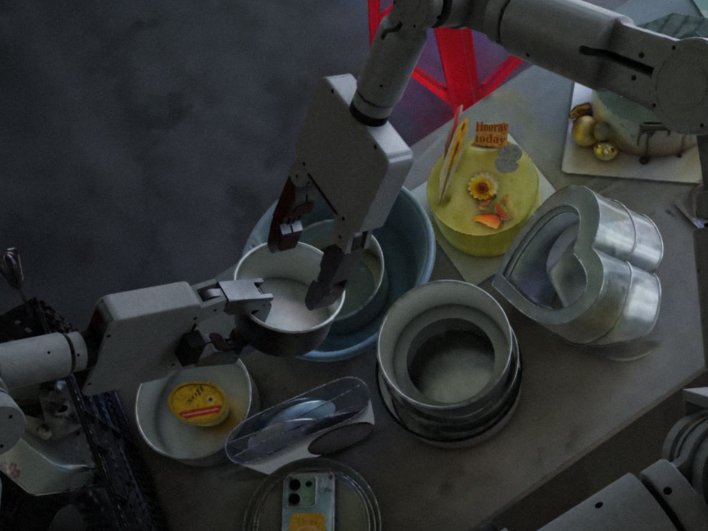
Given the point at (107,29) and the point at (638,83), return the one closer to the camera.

The point at (638,83) is in front.

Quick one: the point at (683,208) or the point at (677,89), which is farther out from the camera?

The point at (683,208) is the more distant one.

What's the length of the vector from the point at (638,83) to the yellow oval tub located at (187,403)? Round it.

The distance is about 1.0 m.

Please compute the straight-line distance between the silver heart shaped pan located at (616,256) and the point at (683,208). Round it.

Around 0.2 m.

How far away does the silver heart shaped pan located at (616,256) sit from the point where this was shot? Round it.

About 1.6 m from the camera.

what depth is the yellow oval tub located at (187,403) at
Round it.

The yellow oval tub located at (187,403) sits about 1.7 m away.

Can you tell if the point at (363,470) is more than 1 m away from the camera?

Yes.

